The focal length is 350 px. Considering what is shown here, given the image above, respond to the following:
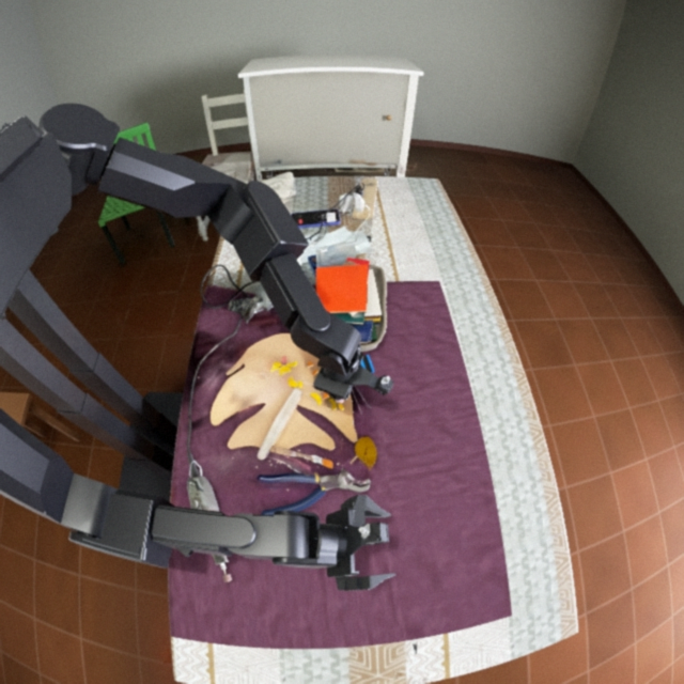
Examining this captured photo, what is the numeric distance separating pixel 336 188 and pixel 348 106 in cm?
75.8

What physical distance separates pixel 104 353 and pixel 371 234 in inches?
64.29

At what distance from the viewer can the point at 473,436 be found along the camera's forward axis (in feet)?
2.344

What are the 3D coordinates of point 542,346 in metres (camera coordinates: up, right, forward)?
(-0.027, 1.144, 1.751)

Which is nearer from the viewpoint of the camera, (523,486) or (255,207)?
(255,207)

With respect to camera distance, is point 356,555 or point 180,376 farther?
point 180,376

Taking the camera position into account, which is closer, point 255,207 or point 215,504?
point 255,207

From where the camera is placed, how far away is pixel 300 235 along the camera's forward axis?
1.951ft

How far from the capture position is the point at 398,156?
6.064ft

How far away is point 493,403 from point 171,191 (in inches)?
31.23

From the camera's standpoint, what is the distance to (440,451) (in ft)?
2.284

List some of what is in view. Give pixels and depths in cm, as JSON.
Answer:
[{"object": "patterned rag", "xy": [262, 297], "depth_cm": 87.9}, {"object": "blue handled pliers", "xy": [337, 482], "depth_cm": 64.8}, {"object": "long flat whitish strip", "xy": [264, 452], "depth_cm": 67.8}, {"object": "square orange tile", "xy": [350, 280], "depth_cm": 86.9}]

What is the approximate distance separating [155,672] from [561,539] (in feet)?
5.218

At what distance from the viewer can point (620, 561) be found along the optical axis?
1057mm

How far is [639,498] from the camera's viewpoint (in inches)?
48.16

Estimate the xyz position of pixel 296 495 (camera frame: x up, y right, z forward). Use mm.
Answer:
(-306, -91, 642)

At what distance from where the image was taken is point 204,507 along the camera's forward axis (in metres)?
0.570

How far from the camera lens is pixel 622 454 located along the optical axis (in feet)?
4.497
